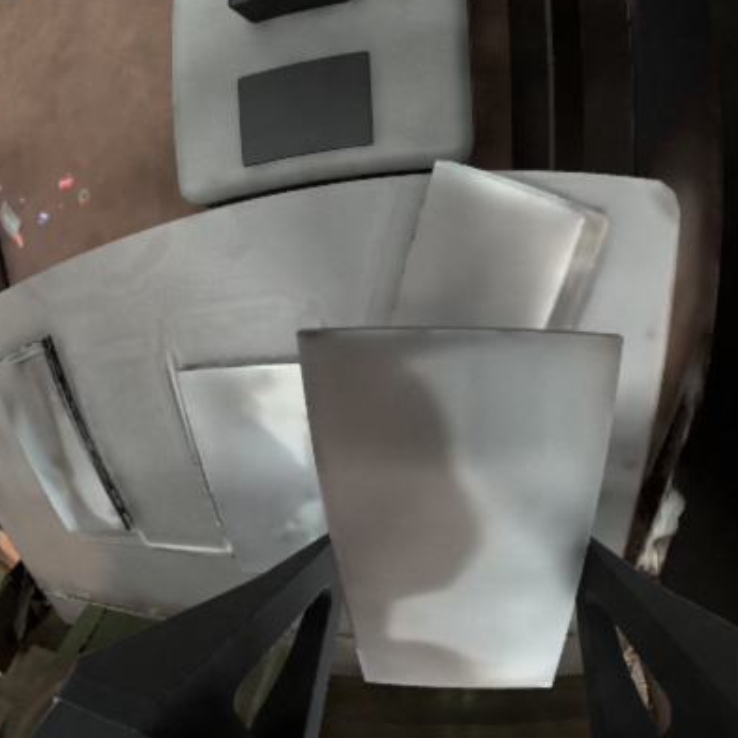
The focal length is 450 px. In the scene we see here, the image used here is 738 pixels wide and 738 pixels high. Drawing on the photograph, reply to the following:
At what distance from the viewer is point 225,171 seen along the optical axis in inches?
25.32

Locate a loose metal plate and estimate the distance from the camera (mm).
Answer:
[437, 471], 91 mm

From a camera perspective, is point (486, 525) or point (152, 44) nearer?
point (486, 525)

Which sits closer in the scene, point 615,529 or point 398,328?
point 398,328

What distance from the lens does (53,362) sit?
192 mm

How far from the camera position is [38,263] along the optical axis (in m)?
0.976

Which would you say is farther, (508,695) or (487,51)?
(487,51)

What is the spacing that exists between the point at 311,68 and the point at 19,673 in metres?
0.778

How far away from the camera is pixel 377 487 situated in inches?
3.74

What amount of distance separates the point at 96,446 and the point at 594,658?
0.793 feet

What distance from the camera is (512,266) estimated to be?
0.143 metres

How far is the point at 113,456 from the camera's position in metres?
0.211

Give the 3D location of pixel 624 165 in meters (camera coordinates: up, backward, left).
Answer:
(0.403, -0.685, -0.445)

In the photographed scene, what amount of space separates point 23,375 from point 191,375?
110 millimetres

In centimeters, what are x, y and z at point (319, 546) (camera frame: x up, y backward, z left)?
(-4.0, -9.8, 1.2)

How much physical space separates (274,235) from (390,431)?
0.326 ft

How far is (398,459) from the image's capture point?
0.301 ft

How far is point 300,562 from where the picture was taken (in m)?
0.087
